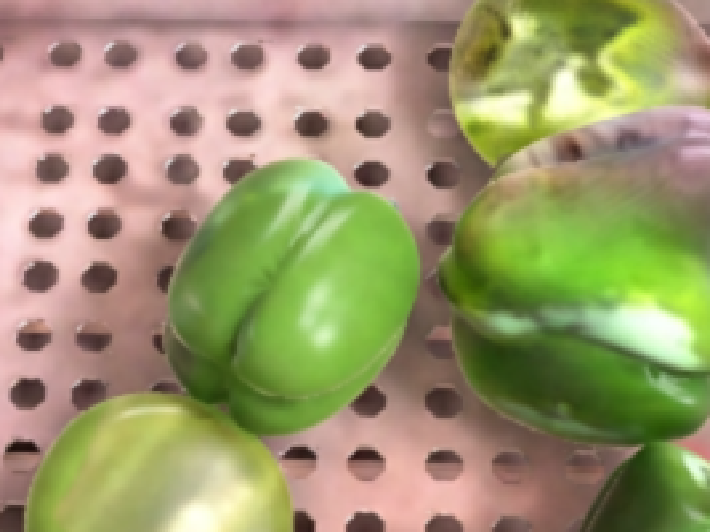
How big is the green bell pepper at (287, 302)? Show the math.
Actual span ≈ 7.1 cm
Edges: (224, 404), (358, 191)
Span in pixels = sqrt((358 - 224)^2 + (404 - 191)^2) = 252 px
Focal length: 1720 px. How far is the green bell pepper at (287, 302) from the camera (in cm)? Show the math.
Depth = focal length * actual span / span in pixels = 1720 * 7.1 / 252 = 48.5 cm
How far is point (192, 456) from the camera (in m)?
0.475
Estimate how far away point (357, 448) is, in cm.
51.2
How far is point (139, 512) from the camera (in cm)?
46.9
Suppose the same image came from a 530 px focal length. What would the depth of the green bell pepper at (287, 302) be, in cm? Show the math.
Depth = focal length * actual span / span in pixels = 530 * 7.1 / 252 = 14.9 cm
